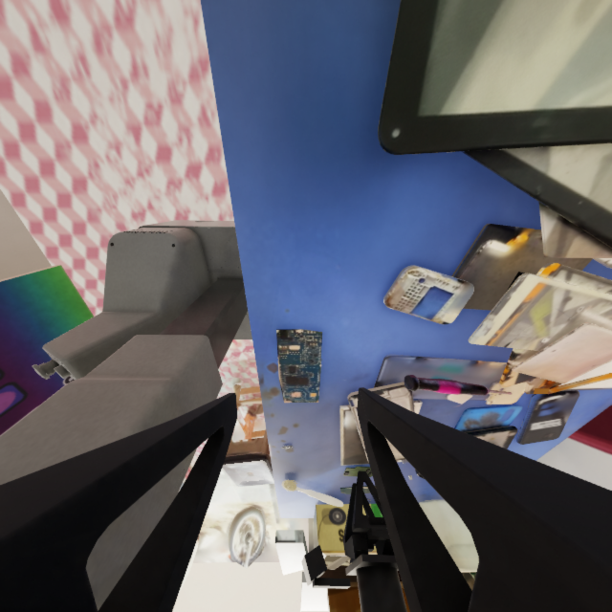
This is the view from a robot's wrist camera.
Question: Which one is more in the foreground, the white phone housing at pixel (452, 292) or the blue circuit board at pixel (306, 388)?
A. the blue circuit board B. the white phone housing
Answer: B

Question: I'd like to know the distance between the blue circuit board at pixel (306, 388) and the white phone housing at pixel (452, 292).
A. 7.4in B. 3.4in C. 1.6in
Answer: A

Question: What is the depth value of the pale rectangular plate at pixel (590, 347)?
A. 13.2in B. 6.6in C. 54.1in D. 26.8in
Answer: B

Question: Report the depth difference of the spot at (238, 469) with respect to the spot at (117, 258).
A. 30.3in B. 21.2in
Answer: B

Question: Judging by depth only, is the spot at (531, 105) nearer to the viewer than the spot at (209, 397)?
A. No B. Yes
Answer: B

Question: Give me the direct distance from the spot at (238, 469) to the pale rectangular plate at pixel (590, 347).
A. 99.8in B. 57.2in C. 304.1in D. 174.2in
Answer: B

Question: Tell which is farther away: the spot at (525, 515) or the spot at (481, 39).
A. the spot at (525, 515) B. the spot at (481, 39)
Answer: B

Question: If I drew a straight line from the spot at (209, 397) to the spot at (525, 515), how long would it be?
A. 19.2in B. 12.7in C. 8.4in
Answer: A

